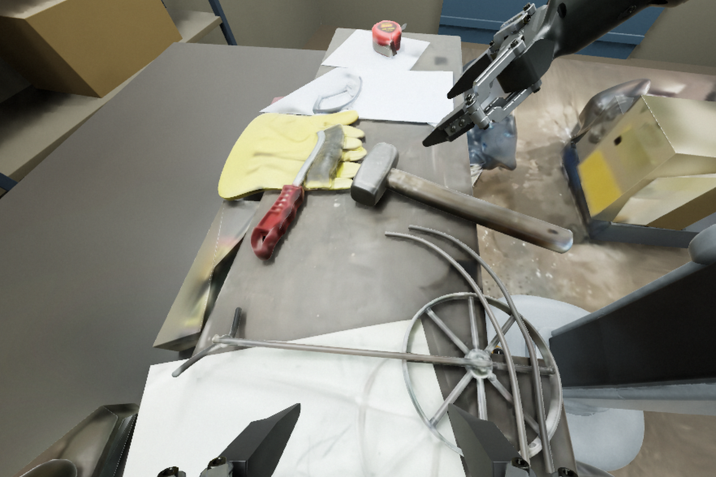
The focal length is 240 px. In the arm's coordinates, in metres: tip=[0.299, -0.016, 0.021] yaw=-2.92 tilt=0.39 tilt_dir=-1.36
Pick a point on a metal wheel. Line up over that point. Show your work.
Metal wheel: pixel (480, 371)
Spot straight below the gripper: (376, 393)
Offset right in the picture ≈ 0.105 m
Offset up in the picture ≈ 0.020 m
Picture right, in the arm's axes = (cos(yaw), sin(yaw)) = (cos(-2.92), sin(-2.92)) = (-0.976, -0.220)
Picture up, in the arm's axes = (-sin(yaw), cos(yaw)) = (0.220, -0.976)
Move = offset right · picture right + offset up · picture up = 0.105 · (-0.976, -0.220) + 0.020 · (0.220, -0.976) = (-0.098, -0.043) m
New position = tip + move = (0.299, -0.016) + (-0.098, -0.043) = (0.201, -0.059) m
Length of the move = √((-0.098)² + (-0.043)²) = 0.107 m
Lined up before moving (within 0.02 m)? 0.107 ≥ 0.02, so no
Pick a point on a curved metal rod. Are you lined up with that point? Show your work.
Curved metal rod: pixel (524, 441)
Spot straight below the gripper: (376, 393)
Offset right in the picture ≈ 0.128 m
Offset up in the picture ≈ -0.035 m
Picture right, in the arm's axes = (cos(yaw), sin(yaw)) = (cos(-2.92), sin(-2.92)) = (-0.976, -0.220)
Picture up, in the arm's axes = (-sin(yaw), cos(yaw)) = (0.220, -0.976)
Move = offset right · picture right + offset up · picture up = 0.128 · (-0.976, -0.220) + (-0.035) · (0.220, -0.976) = (-0.133, 0.006) m
New position = tip + move = (0.299, -0.016) + (-0.133, 0.006) = (0.166, -0.010) m
Length of the move = √((-0.133)² + 0.006²) = 0.133 m
Lined up (within 0.02 m)? 0.133 ≥ 0.02, so no
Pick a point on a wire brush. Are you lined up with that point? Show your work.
Wire brush: pixel (273, 223)
Spot straight below the gripper: (376, 393)
Offset right in the picture ≈ -0.142 m
Offset up in the picture ≈ 0.202 m
Picture right, in the arm's axes = (cos(yaw), sin(yaw)) = (cos(-2.92), sin(-2.92)) = (-0.976, -0.220)
Picture up, in the arm's axes = (-sin(yaw), cos(yaw)) = (0.220, -0.976)
Move = offset right · picture right + offset up · picture up = -0.142 · (-0.976, -0.220) + 0.202 · (0.220, -0.976) = (0.183, -0.166) m
New position = tip + move = (0.299, -0.016) + (0.183, -0.166) = (0.482, -0.182) m
Length of the move = √(0.183² + (-0.166)²) = 0.247 m
Lined up (within 0.02 m)? 0.247 ≥ 0.02, so no
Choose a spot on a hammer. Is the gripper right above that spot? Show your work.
Hammer: pixel (364, 188)
Spot straight below the gripper: (376, 393)
Offset right in the picture ≈ -0.019 m
Offset up in the picture ≈ 0.245 m
Picture right, in the arm's axes = (cos(yaw), sin(yaw)) = (cos(-2.92), sin(-2.92)) = (-0.976, -0.220)
Picture up, in the arm's axes = (-sin(yaw), cos(yaw)) = (0.220, -0.976)
Move = offset right · picture right + offset up · picture up = -0.019 · (-0.976, -0.220) + 0.245 · (0.220, -0.976) = (0.072, -0.235) m
New position = tip + move = (0.299, -0.016) + (0.072, -0.235) = (0.371, -0.251) m
Length of the move = √(0.072² + (-0.235)²) = 0.246 m
Lined up (within 0.02 m)? 0.246 ≥ 0.02, so no
